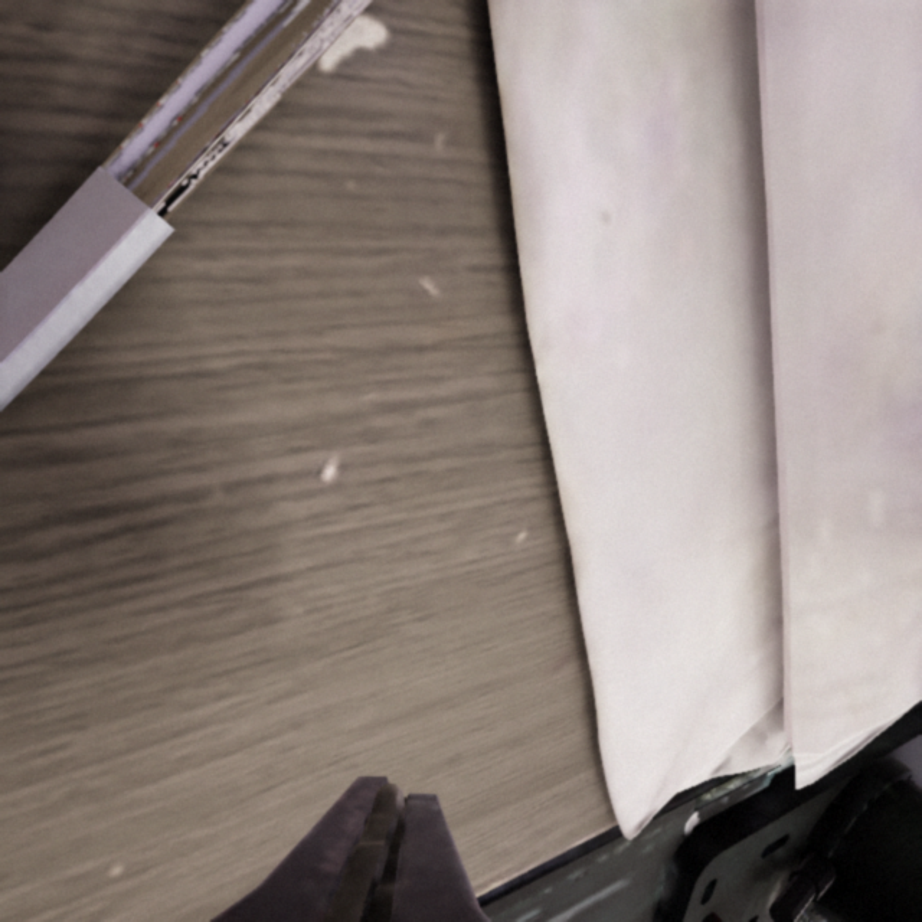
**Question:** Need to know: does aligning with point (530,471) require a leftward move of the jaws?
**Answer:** No

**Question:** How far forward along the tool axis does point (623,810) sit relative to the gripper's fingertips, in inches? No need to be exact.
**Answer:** 3 in

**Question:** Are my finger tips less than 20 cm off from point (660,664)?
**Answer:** Yes

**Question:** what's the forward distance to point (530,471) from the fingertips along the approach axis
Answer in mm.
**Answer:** 73 mm

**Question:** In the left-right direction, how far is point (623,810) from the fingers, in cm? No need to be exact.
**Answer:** Right: 5 cm

